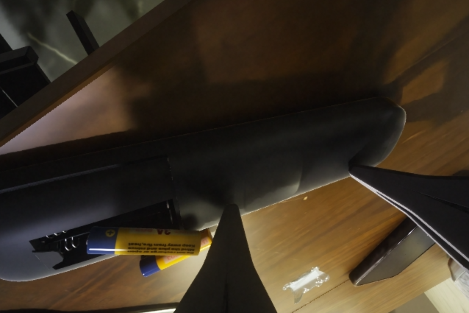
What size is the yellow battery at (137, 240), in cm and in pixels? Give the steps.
Physical size ≈ 4.3 cm
Edges: (86, 239), (200, 242)
Size in the image = √((200 − 86)² + (242 − 239)²) = 114 px
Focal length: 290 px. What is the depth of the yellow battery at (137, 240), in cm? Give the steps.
Depth = focal length × physical size ÷ size in the image = 290 × 4.3 ÷ 114 = 10.9 cm
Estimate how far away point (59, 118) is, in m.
0.102
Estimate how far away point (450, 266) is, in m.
0.427
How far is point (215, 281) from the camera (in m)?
0.083
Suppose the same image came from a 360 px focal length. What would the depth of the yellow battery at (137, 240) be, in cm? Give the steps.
Depth = focal length × physical size ÷ size in the image = 360 × 4.3 ÷ 114 = 13.6 cm
